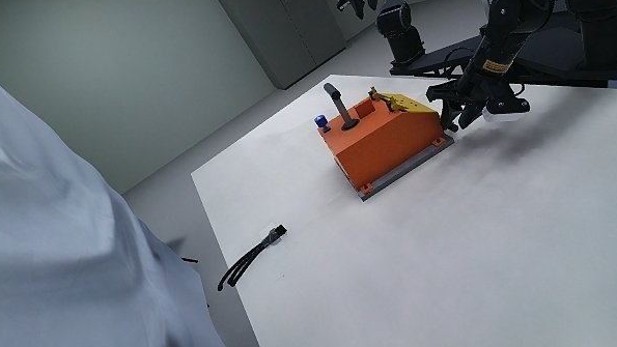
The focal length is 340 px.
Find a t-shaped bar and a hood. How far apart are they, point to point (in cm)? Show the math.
T-shaped bar: at (339, 104), depth ≈ 66.3 cm
Hood: at (360, 147), depth ≈ 63.0 cm
Gap in the image plane ≈ 9.6 cm
Depth gap = 66.3 - 63.0 = 3.3 cm
Total distance = √(gap in the image plane² + depth gap²) = √(9.6² + 3.3²) = 10.2 cm
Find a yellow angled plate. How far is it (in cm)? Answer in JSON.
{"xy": [410, 105], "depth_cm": 68.6}
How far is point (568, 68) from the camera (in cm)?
64.5
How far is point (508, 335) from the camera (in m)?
0.36
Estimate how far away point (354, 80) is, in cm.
127.3
